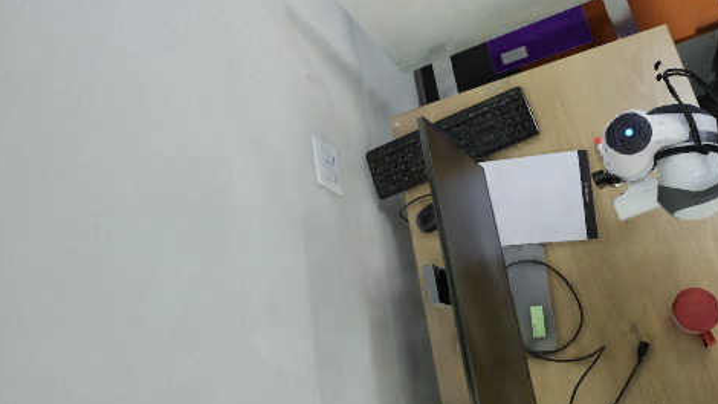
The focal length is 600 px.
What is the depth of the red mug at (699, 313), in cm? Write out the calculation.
Actual size ≈ 8.7 cm
Edges: (687, 331), (714, 295)
Size in pixels = √((714 - 687)² + (331 - 295)²) = 45 px
Distance = focal length × actual size / size in pixels = 600 × 8.7 / 45 = 116.0 cm
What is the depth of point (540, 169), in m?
1.457
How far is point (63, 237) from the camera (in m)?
0.661
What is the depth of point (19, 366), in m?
0.575
